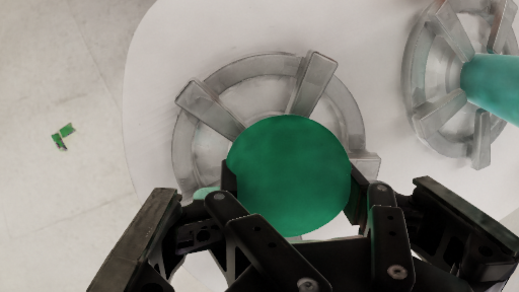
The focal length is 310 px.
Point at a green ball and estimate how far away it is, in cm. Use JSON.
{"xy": [304, 158], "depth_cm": 12.8}
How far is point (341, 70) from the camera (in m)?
0.192
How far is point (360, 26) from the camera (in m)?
0.183
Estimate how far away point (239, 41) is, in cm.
18.7
